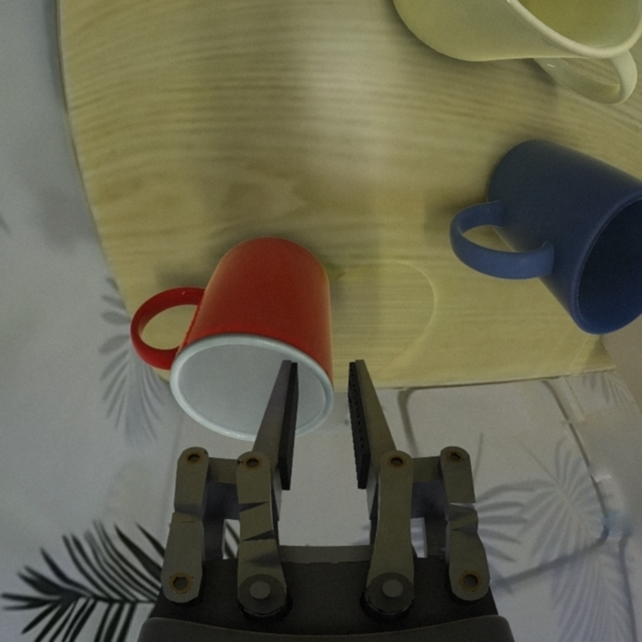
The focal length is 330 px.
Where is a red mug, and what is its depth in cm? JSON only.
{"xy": [267, 302], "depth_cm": 14.7}
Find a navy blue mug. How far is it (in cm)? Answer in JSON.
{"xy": [558, 239], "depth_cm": 11.6}
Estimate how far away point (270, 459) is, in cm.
10.1
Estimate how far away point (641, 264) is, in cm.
12.1
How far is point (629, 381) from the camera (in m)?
0.22
